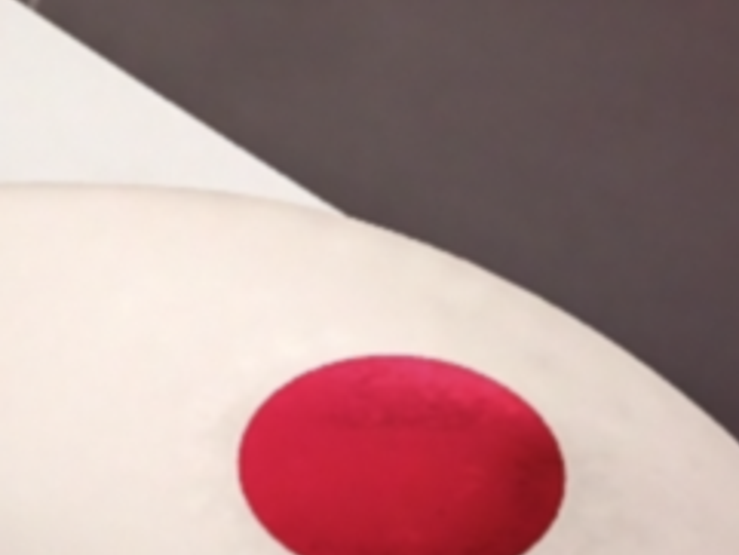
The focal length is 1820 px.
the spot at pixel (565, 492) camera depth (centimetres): 9.0
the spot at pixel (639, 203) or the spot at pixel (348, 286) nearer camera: spot at pixel (348, 286)
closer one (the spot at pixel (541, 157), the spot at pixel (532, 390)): spot at pixel (532, 390)
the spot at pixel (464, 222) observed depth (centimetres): 88.3
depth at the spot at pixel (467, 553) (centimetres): 8.6
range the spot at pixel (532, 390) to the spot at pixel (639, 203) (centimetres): 73.7
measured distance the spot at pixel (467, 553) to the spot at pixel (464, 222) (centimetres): 79.9
